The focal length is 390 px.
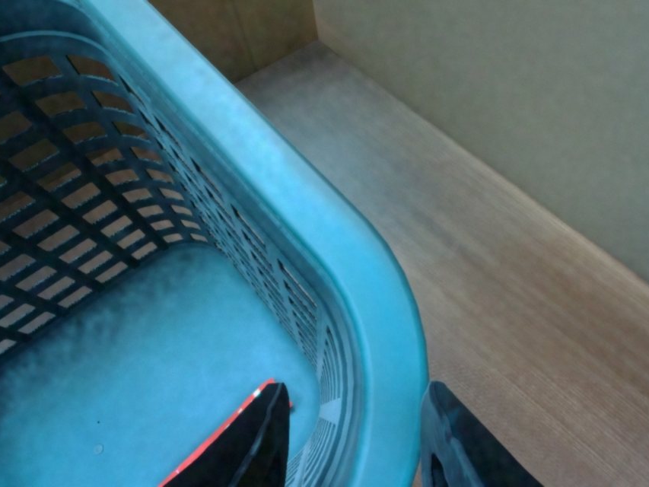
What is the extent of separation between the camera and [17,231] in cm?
46.1

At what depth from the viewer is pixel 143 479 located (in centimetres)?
32.8

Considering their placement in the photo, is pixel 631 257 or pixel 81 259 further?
pixel 631 257

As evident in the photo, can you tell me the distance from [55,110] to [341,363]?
0.449m

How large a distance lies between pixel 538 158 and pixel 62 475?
1.691 feet

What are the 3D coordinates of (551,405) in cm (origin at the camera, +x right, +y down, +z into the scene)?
(20.8, 14.8, 34.6)

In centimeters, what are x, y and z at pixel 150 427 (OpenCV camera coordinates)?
(-14.7, 15.6, 34.3)

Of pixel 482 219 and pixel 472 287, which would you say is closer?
pixel 472 287

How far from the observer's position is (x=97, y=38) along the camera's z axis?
19.8 centimetres

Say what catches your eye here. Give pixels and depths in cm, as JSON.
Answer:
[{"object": "plastic basket", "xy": [42, 397], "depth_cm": 36.0}]

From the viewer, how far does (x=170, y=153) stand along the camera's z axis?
23.7 centimetres

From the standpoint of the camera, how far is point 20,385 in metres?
0.366

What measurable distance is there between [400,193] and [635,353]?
0.280m

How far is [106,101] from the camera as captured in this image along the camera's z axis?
452mm

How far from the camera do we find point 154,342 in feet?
1.221

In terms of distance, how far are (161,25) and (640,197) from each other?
382 mm

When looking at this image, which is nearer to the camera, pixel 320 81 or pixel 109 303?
pixel 109 303

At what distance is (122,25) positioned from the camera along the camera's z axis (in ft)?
0.552
